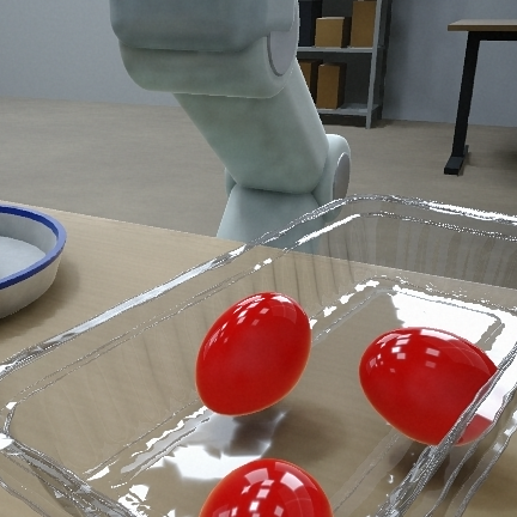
Query: The cherry tomato at pixel 236,376 width?
Result: 29 mm.
Query: Quick one: depth of the cherry tomato at pixel 236,376?
Result: 176 mm.
